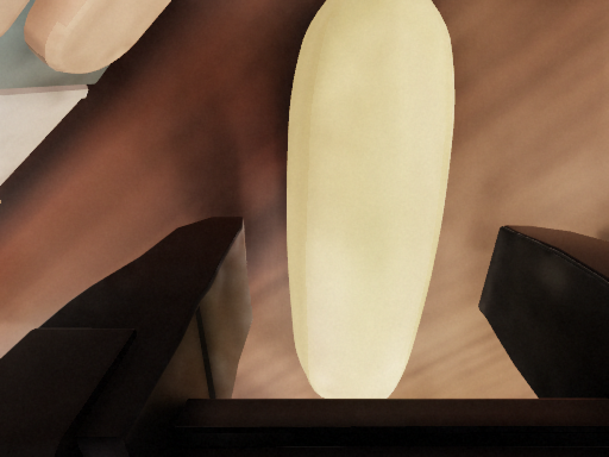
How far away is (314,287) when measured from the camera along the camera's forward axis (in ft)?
0.209

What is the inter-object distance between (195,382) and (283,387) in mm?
78

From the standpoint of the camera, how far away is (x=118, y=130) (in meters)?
0.076

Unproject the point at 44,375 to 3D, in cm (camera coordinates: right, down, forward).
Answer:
(-2.3, 1.3, 3.0)

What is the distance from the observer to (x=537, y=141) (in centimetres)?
7.6

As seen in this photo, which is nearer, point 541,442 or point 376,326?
point 541,442

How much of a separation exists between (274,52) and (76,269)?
0.076 metres

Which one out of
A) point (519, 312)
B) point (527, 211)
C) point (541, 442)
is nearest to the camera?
point (541, 442)

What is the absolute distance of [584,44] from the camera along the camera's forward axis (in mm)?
68

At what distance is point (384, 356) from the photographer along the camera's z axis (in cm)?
6.9

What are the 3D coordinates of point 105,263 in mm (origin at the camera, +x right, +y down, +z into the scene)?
(-54, 9, 91)

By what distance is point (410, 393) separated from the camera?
4.36 inches

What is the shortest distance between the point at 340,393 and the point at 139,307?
5.2cm

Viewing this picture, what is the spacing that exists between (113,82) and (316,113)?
0.049m

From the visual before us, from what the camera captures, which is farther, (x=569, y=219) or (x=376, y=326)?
(x=569, y=219)

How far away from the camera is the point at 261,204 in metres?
0.083

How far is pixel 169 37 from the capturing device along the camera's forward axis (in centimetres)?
6.8
